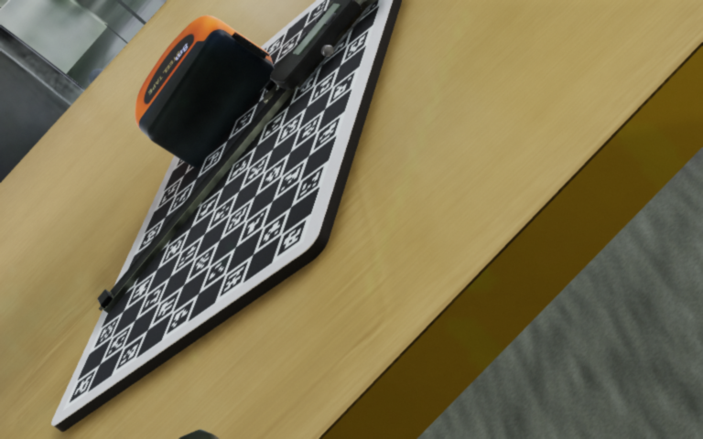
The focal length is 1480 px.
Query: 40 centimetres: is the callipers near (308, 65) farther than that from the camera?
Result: yes
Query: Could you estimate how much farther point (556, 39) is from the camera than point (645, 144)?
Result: 8.9 centimetres
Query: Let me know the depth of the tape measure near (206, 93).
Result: 85.1 centimetres
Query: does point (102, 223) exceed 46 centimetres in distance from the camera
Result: yes
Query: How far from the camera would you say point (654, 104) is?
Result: 50.6 centimetres
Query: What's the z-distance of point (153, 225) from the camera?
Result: 85.4 centimetres
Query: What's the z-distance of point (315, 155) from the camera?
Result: 71.4 centimetres
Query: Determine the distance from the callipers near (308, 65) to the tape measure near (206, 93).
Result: 8.0 centimetres
